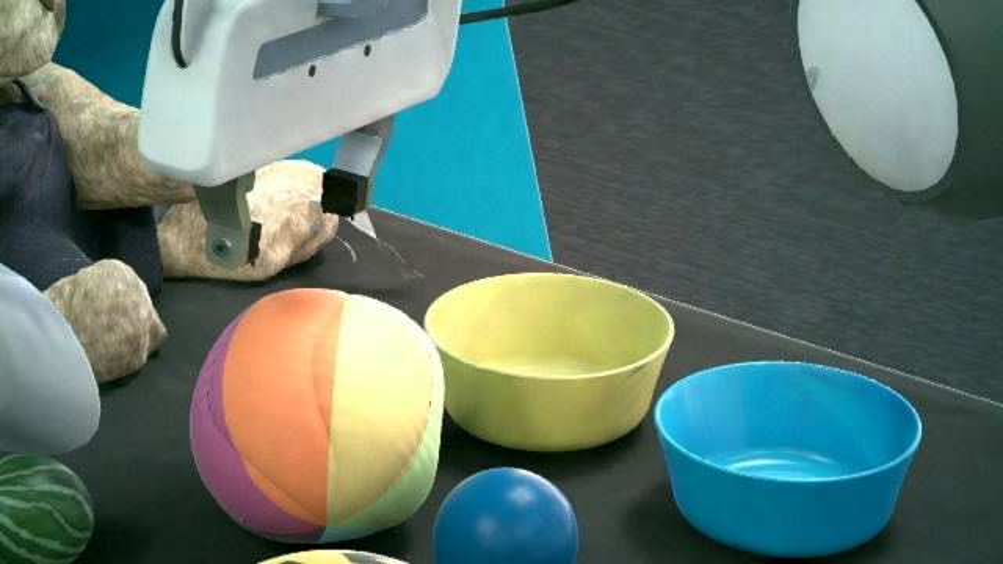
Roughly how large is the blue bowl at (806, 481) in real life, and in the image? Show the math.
True size ≈ 10.6 cm
Opposite edges: (666, 459), (911, 459)
Size in pixels = 911 - 666 = 245 px
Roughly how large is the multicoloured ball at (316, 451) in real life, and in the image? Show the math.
True size ≈ 10.9 cm
Opposite edges: (316, 288), (316, 543)
Size in pixels = 543 - 288 = 255 px
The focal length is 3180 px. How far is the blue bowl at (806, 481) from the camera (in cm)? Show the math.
Distance from the camera = focal length · true size / size in pixels = 3180 · 10.6 / 245 = 137.6 cm
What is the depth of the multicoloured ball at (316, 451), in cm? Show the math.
Distance from the camera = focal length · true size / size in pixels = 3180 · 10.9 / 255 = 135.9 cm
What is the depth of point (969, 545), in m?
1.395
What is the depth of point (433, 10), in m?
1.380
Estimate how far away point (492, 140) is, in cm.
228.8
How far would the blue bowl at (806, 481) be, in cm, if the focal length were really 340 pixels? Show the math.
Distance from the camera = focal length · true size / size in pixels = 340 · 10.6 / 245 = 14.7 cm
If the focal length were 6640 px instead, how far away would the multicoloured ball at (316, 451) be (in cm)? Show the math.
Distance from the camera = focal length · true size / size in pixels = 6640 · 10.9 / 255 = 283.8 cm
